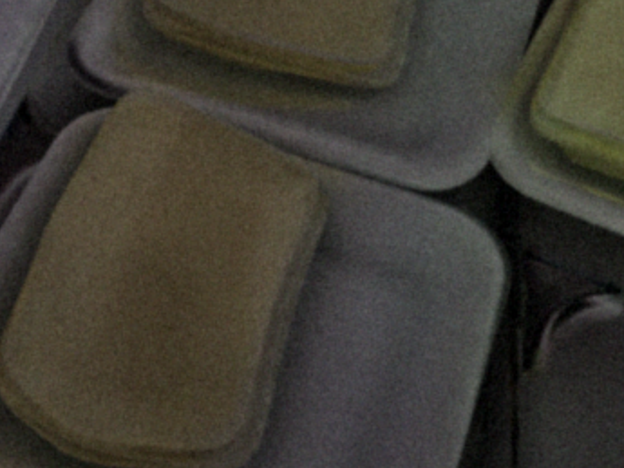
1. is the cheese portion at (152, 344) thinner than 18 cm across
a: Yes b: No
a
2. what depth is the cheese portion at (152, 344) at
a: 33.2 cm b: 18.2 cm
a
